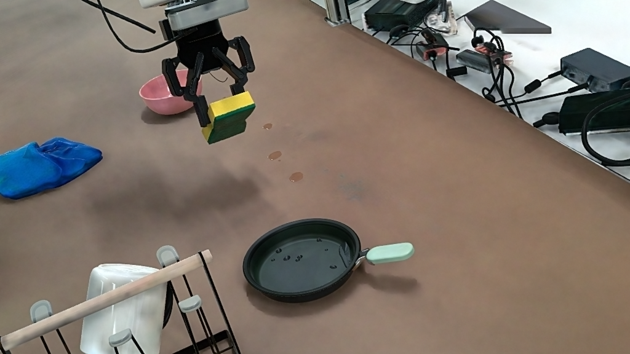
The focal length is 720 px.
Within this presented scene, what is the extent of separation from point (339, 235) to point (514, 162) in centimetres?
31.2

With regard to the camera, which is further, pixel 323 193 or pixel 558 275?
pixel 323 193

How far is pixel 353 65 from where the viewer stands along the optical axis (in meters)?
1.561

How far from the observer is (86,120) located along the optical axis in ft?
5.215

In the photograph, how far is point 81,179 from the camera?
136.5cm

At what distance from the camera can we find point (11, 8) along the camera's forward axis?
2.512m

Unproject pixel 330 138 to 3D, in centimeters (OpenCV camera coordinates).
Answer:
(2.7, -7.0, 131.2)

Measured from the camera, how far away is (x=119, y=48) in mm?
1950

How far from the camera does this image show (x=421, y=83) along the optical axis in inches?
56.10

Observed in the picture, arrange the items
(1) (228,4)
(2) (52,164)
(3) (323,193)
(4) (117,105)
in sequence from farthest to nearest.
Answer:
(4) (117,105) → (2) (52,164) → (3) (323,193) → (1) (228,4)

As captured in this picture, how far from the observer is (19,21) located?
2.357 m

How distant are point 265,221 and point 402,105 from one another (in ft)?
1.295

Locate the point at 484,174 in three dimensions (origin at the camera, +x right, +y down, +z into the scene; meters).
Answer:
(0.264, -0.003, 1.123)

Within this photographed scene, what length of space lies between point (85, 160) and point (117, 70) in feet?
1.590

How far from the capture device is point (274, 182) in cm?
122.3

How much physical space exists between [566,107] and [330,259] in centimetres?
49.1

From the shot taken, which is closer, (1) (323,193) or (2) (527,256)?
(2) (527,256)

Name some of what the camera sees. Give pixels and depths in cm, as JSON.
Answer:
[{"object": "black pan", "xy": [319, 249], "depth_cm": 104.0}, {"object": "blue cloth", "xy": [48, 165], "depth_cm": 135.6}, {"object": "black mug rack", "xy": [38, 315], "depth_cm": 78.8}]
